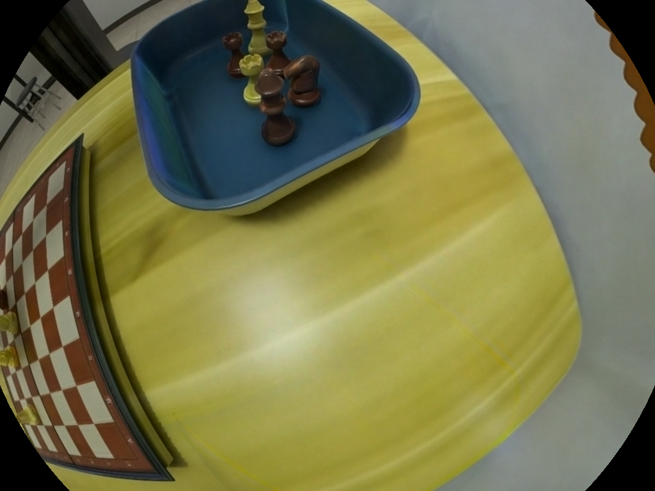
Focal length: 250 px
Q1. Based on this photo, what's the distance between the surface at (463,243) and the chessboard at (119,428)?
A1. About 30.0 cm, straight-line.

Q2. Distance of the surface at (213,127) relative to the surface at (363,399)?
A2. I get 23.0 cm.

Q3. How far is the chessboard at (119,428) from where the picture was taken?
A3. Its depth is about 10.0 cm.

